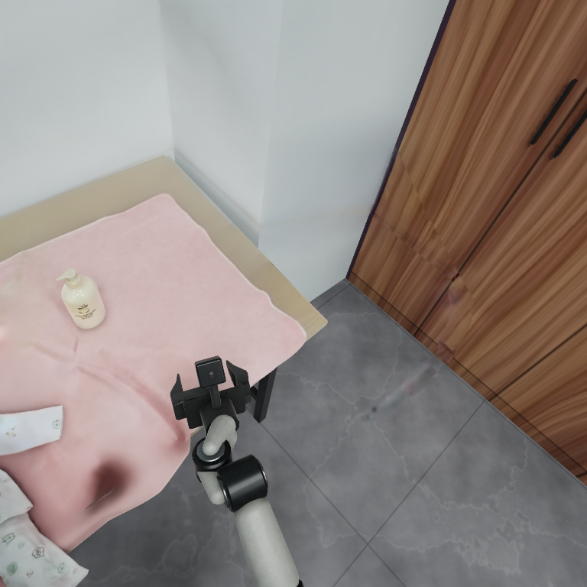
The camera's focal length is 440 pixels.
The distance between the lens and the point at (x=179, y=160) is 5 feet.
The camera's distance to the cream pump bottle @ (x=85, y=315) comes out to 3 feet.
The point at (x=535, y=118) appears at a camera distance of 4 feet.
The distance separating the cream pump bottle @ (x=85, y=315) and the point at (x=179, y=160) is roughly 2 feet.
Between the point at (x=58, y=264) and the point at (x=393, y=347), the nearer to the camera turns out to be the point at (x=58, y=264).
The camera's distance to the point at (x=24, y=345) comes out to 3 feet.
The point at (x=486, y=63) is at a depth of 4 feet.
